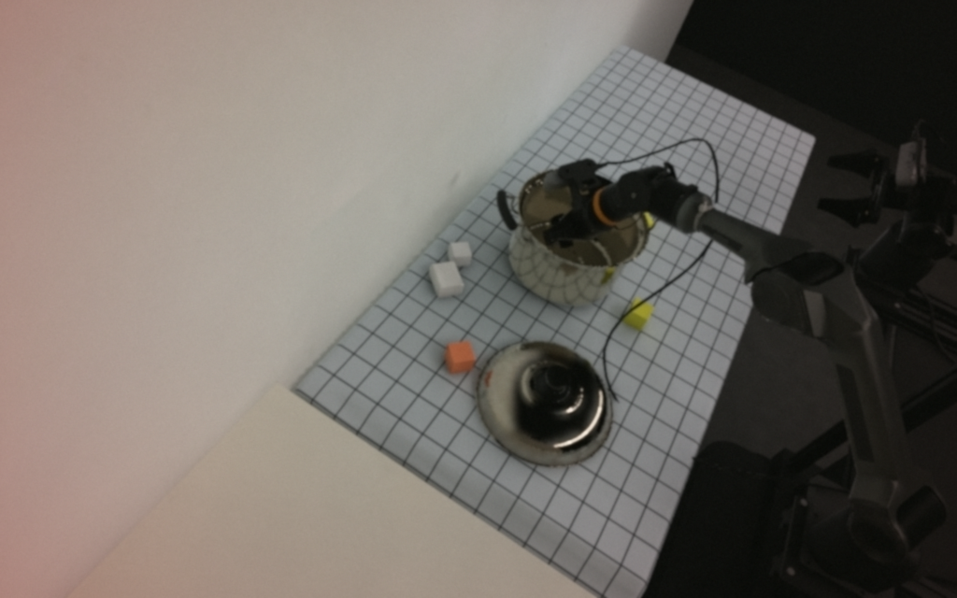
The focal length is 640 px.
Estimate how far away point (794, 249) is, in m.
0.743
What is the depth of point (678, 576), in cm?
139.7
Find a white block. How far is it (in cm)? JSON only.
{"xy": [453, 286], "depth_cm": 101.8}
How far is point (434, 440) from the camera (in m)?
0.878
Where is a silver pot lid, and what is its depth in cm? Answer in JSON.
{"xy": [546, 379], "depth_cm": 91.3}
